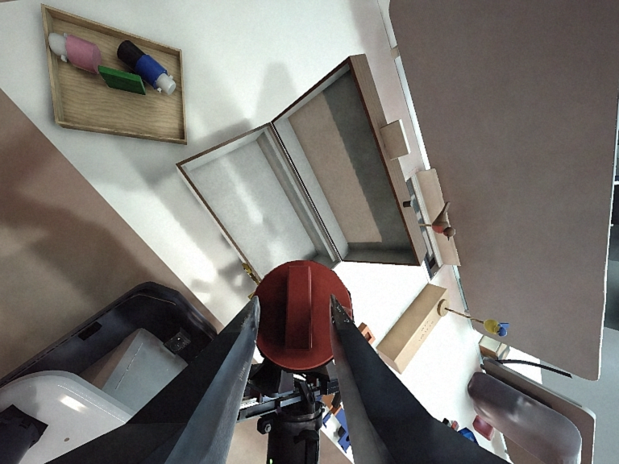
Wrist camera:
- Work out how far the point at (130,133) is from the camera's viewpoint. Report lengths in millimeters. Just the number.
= 284
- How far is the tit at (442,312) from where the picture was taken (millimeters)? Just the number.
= 645
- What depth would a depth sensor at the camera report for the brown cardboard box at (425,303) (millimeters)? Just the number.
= 658
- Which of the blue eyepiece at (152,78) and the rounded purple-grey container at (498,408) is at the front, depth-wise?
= blue eyepiece
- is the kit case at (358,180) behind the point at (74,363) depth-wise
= no
